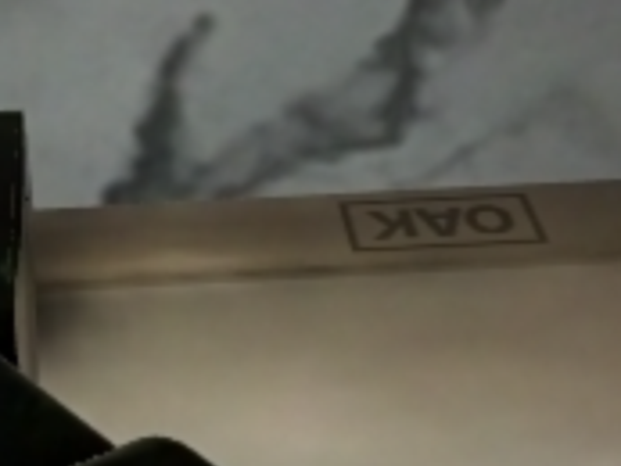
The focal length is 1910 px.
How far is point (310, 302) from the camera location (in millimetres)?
162

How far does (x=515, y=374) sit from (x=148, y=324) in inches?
1.27

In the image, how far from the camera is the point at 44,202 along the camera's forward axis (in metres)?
0.255

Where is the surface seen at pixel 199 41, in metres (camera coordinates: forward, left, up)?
(0.246, 0.014, 0.025)

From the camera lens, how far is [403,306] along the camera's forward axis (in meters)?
0.163

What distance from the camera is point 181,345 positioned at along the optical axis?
162 millimetres

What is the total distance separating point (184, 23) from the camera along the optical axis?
0.804 feet

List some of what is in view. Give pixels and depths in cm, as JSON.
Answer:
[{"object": "wooden block", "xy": [321, 403], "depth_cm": 16.7}]

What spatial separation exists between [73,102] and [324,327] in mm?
95

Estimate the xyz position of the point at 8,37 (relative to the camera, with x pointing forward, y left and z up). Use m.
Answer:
(0.243, 0.039, 0.025)

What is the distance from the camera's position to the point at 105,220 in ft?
0.552

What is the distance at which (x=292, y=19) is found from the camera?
24.6 cm

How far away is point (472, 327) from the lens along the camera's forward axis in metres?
0.165
